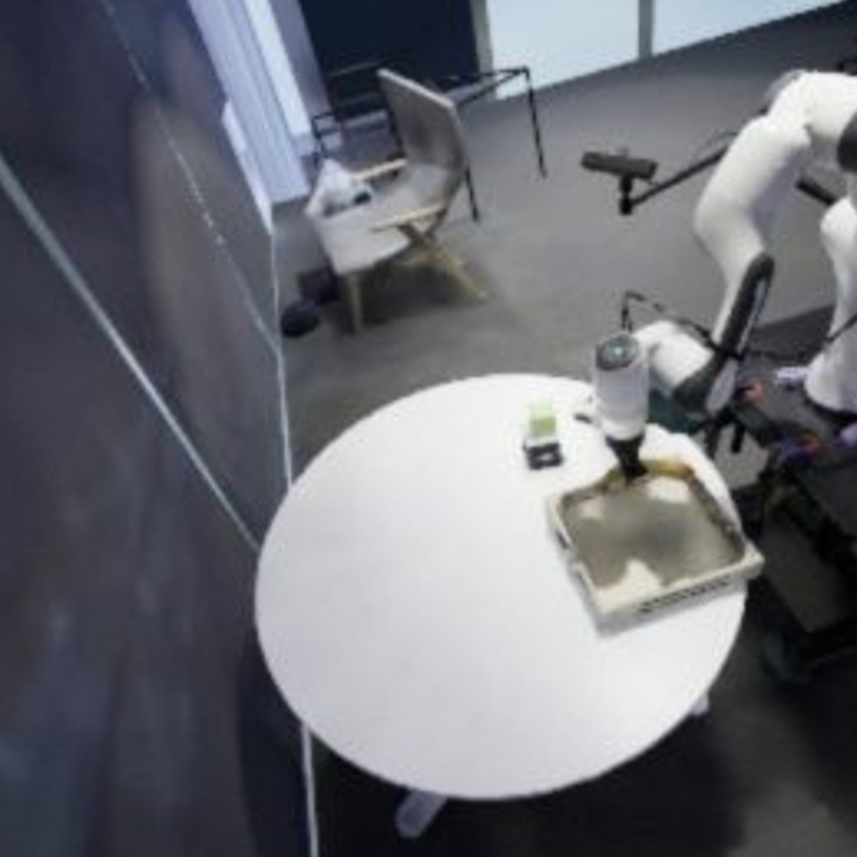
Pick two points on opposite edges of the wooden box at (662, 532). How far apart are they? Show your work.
Actual size ≈ 31.3 cm
Endpoints: (572, 564), (724, 511)
Size in pixels = √((724 − 572)² + (564 − 511)²) = 161 px
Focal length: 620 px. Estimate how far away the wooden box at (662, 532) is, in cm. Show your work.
Distance = focal length × actual size ÷ size in pixels = 620 × 31.3 ÷ 161 = 120.5 cm
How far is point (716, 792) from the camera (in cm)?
151.1
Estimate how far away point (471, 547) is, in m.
1.270
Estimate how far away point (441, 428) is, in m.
1.548
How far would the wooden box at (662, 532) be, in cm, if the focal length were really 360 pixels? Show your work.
Distance = focal length × actual size ÷ size in pixels = 360 × 31.3 ÷ 161 = 70.0 cm
